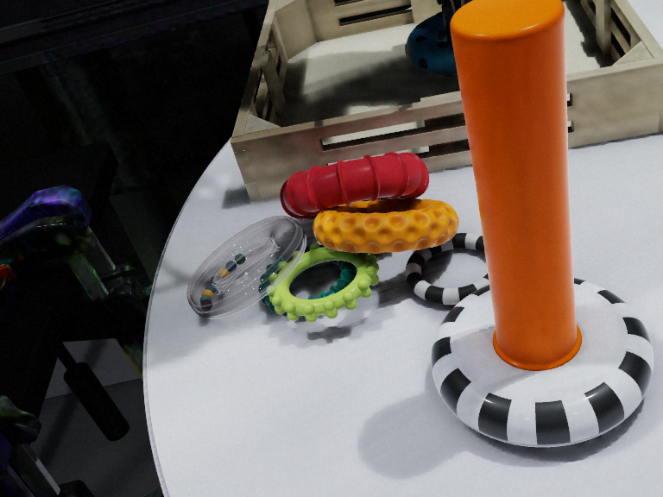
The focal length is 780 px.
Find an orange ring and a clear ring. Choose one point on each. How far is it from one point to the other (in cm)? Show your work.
Orange ring: at (365, 227), depth ≈ 43.9 cm
Clear ring: at (249, 282), depth ≈ 44.4 cm
Offset in the image plane ≈ 7.3 cm
Depth offset = 44.4 - 43.9 = 0.5 cm
Straight-line distance = √(offset in the image plane² + depth offset²) = √(7.3² + 0.5²) = 7.3 cm
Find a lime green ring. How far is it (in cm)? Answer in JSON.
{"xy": [323, 305], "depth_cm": 43.6}
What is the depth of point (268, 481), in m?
0.382
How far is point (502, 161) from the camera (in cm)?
30.1
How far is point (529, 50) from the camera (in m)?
0.271
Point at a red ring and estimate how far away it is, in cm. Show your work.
Location: (327, 179)
Edge pixels: (280, 198), (427, 168)
Size in the image = √((427 - 280)² + (198 - 168)²) = 150 px
Real size ≈ 9.3 cm
Distance from the camera = focal length × real size / size in the image = 780 × 9.3 / 150 = 48.4 cm
